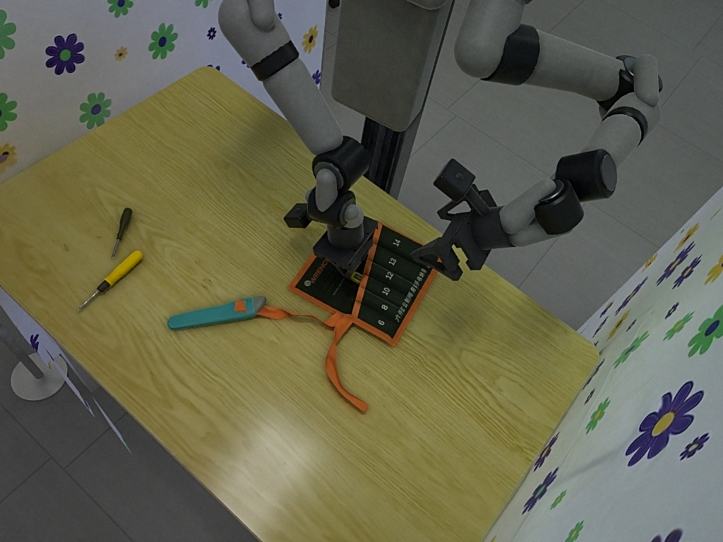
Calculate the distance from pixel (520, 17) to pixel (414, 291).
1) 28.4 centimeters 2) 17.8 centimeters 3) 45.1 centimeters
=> 3) 45.1 centimeters
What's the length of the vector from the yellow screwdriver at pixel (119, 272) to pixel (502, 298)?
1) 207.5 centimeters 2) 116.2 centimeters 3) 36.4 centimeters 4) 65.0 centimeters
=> 4) 65.0 centimeters
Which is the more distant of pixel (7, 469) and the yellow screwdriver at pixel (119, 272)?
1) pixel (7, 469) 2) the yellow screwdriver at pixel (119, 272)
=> 1) pixel (7, 469)
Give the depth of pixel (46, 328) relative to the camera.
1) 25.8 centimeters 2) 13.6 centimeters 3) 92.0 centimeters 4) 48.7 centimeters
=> 3) 92.0 centimeters
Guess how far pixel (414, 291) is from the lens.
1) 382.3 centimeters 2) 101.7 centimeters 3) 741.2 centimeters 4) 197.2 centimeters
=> 2) 101.7 centimeters
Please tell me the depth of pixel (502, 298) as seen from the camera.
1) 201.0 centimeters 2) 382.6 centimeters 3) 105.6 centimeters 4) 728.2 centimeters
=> 3) 105.6 centimeters
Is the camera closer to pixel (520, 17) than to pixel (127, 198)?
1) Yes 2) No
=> 1) Yes
